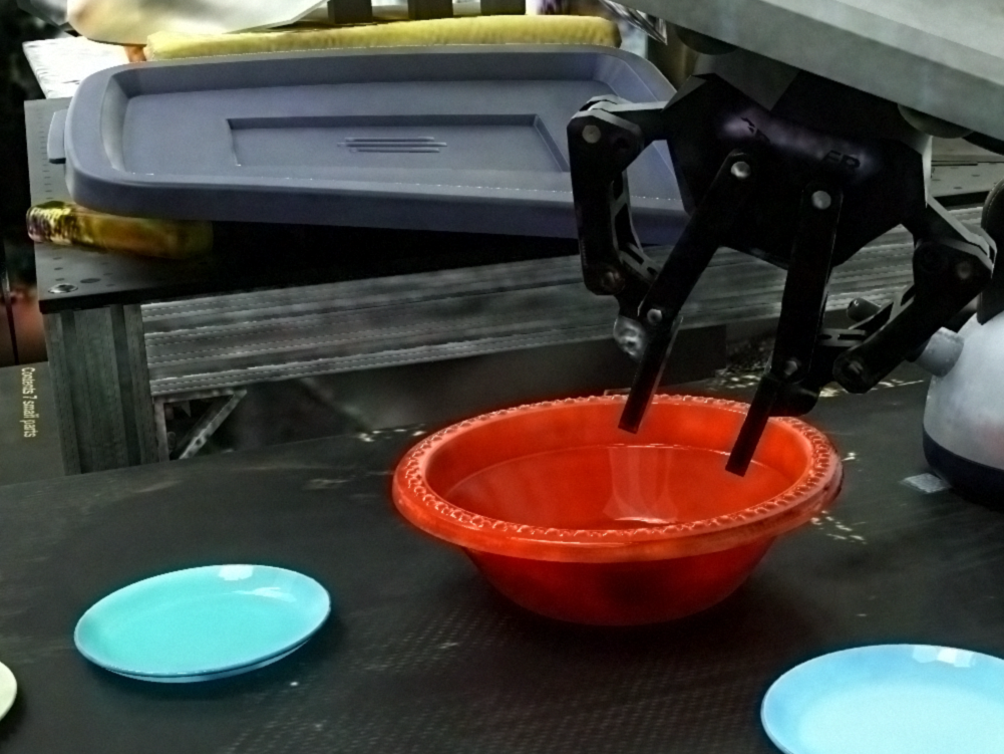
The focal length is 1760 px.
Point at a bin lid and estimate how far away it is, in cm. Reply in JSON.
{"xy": [136, 139], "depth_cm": 99.2}
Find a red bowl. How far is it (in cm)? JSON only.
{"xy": [677, 535], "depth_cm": 61.9}
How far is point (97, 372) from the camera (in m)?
0.918
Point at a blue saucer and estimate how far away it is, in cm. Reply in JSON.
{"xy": [984, 718], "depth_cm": 58.1}
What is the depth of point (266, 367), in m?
0.936
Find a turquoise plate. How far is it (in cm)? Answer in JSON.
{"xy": [176, 621], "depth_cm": 69.7}
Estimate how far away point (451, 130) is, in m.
1.045
